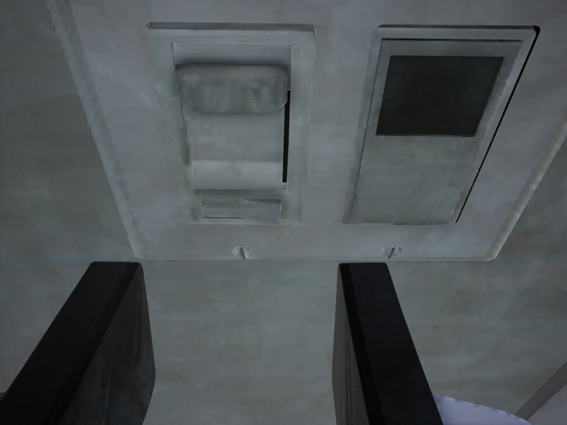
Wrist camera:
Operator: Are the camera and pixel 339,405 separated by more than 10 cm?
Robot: no
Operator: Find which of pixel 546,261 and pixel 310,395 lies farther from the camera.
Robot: Pixel 310,395 sits farther back.
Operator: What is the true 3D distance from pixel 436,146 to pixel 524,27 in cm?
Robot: It comes to 3.4 cm.
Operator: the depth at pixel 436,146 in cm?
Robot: It's 13.9 cm away.
